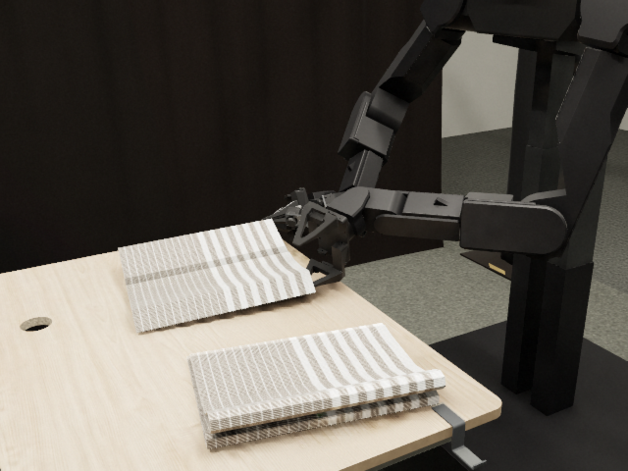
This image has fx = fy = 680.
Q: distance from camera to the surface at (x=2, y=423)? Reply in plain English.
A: Looking through the camera, the surface at (x=2, y=423) is about 0.87 metres away.
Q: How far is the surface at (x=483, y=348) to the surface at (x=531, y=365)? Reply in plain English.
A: Between the surface at (x=483, y=348) and the surface at (x=531, y=365), the distance is 0.21 metres.
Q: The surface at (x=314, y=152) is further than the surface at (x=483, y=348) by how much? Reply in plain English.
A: From the camera, the surface at (x=314, y=152) is more distant than the surface at (x=483, y=348) by 0.89 metres.
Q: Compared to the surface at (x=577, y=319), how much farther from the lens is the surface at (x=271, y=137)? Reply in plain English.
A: How much farther the surface at (x=271, y=137) is than the surface at (x=577, y=319) from the camera: 1.15 metres.
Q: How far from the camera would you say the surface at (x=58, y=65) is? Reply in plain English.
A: The surface at (x=58, y=65) sits 2.16 metres from the camera.
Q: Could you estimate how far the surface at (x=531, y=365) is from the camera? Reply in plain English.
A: The image puts the surface at (x=531, y=365) at a depth of 1.55 metres.
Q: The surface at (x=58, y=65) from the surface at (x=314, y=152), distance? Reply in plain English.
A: The segment joining the surface at (x=58, y=65) and the surface at (x=314, y=152) has a length of 0.97 metres.
